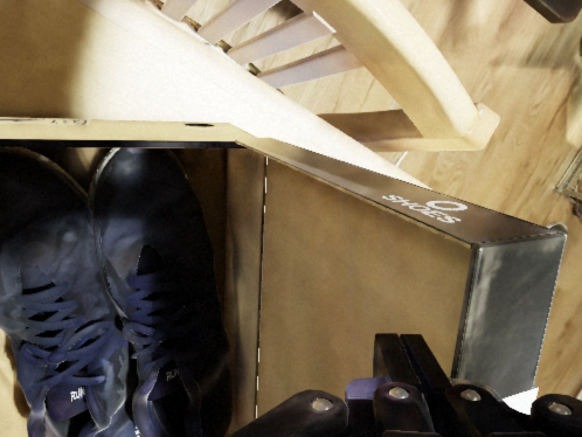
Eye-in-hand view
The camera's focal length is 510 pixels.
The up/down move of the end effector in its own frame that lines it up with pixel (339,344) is 0.04 m down.
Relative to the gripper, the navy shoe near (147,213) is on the left.
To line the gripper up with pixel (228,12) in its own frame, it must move 0.19 m up.
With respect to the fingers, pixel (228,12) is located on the left.
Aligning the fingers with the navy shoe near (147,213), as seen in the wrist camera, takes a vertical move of 0.01 m up.
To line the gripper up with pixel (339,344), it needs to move 0.01 m to the left.
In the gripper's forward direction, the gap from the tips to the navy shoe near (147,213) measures 0.24 m.
